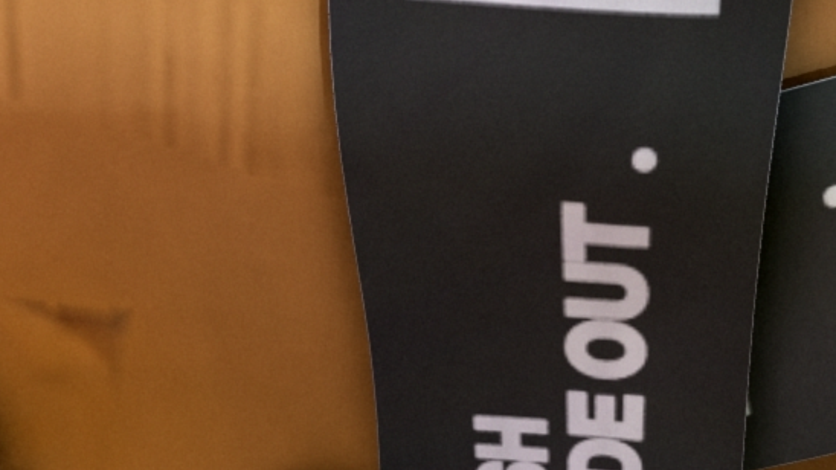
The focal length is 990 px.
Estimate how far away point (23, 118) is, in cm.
9.7
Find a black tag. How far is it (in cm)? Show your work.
Location: (516, 251)
Edges: (357, 266), (756, 284)
Size in the image = √((756 − 357)² + (284 − 266)²) = 399 px
Actual size ≈ 3.9 cm
Depth = focal length × actual size ÷ size in the image = 990 × 3.9 ÷ 399 = 9.7 cm
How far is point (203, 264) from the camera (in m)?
0.102
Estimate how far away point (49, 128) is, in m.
0.097
